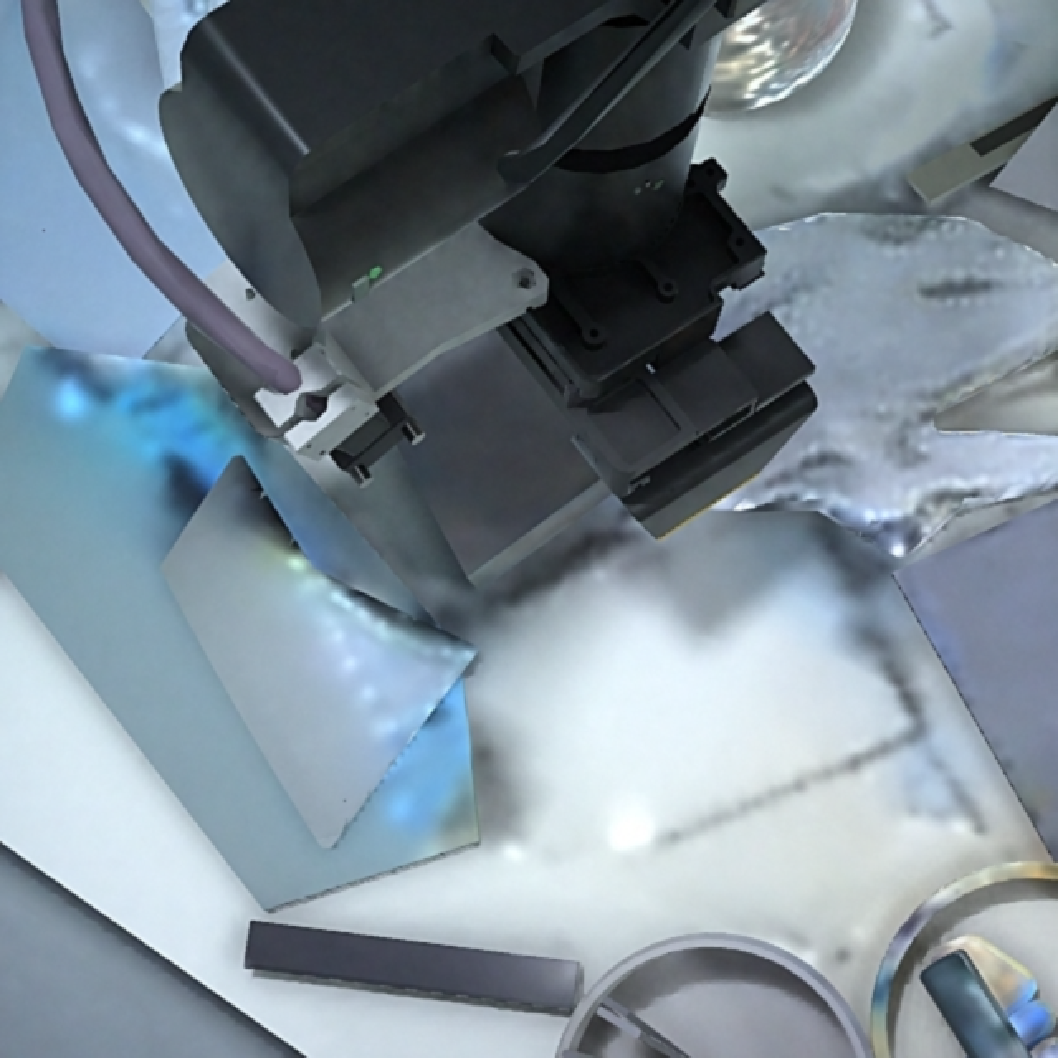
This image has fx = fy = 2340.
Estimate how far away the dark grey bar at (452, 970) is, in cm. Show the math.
Physical size ≈ 9.8 cm
Endpoints: (246, 944), (578, 986)
Size in the image = √((578 - 246)² + (986 - 944)²) = 335 px
Distance from the camera = focal length × physical size / size in the image = 2340 × 9.8 / 335 = 68.5 cm
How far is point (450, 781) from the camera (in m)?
0.693
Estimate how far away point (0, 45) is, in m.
0.762
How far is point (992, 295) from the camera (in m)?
0.689
